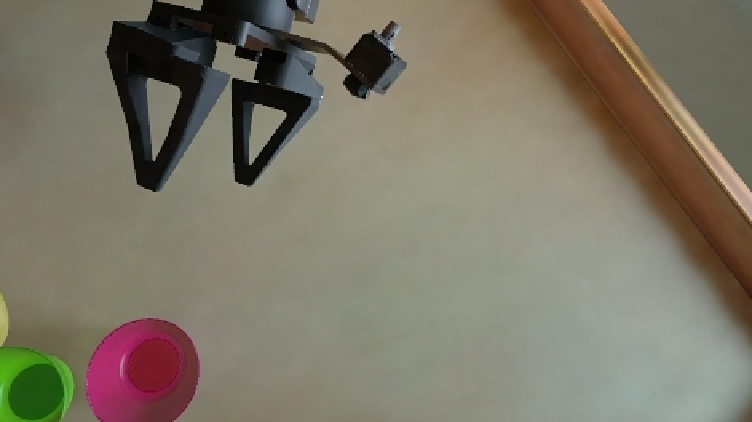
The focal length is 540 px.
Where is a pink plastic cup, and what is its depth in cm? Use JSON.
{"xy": [125, 381], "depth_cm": 45.7}
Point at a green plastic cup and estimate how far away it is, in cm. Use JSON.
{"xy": [32, 402], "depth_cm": 43.8}
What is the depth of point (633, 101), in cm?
63.9
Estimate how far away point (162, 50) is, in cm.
27.5
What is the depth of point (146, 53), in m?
0.277
